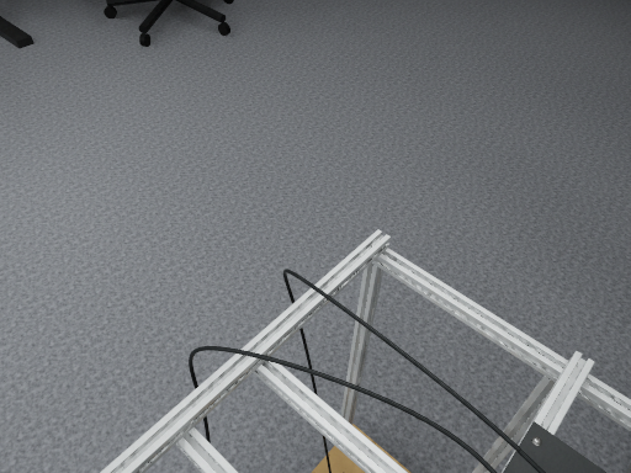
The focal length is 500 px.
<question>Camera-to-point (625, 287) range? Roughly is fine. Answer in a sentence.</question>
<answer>It's 141 centimeters away.</answer>
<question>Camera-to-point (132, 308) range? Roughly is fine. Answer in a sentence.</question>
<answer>It's 131 centimeters away.</answer>
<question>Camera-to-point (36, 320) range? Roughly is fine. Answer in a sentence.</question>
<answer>It's 128 centimeters away.</answer>
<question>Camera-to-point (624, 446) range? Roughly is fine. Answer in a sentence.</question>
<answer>It's 110 centimeters away.</answer>
